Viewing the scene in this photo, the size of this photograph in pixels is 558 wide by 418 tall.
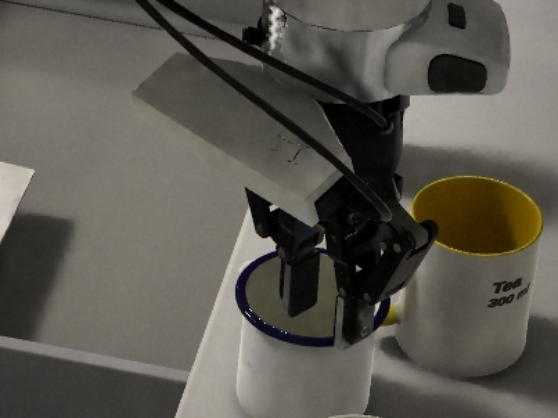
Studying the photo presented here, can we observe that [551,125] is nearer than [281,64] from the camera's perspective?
No

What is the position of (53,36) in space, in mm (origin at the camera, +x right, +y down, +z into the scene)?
(-182, -139, 2680)

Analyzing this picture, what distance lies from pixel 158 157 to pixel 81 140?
0.204 ft

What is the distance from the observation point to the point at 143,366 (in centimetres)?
225.1

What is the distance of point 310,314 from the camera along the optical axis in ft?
6.722

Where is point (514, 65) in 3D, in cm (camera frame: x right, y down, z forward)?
(16.6, -10.1, 234.8)

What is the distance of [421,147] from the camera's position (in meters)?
2.259

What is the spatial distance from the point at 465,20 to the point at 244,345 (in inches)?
12.77

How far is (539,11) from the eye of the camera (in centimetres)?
240.6

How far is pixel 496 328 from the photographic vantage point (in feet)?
6.715

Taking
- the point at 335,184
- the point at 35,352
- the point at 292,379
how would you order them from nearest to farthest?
1. the point at 335,184
2. the point at 292,379
3. the point at 35,352

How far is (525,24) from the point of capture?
239.2cm

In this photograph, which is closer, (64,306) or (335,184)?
(335,184)

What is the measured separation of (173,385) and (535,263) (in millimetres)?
317

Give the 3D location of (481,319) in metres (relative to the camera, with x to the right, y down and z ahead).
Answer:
(0.124, 0.067, 2.038)

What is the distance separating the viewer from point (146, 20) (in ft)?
8.867

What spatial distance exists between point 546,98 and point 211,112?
2.077 ft

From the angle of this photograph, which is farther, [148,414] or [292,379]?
[148,414]

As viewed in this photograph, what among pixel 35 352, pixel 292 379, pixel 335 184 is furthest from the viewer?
pixel 35 352

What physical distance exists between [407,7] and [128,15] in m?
1.009

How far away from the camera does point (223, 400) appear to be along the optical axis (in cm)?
202.9

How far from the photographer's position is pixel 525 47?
93.20 inches

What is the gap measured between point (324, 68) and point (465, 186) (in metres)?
0.368
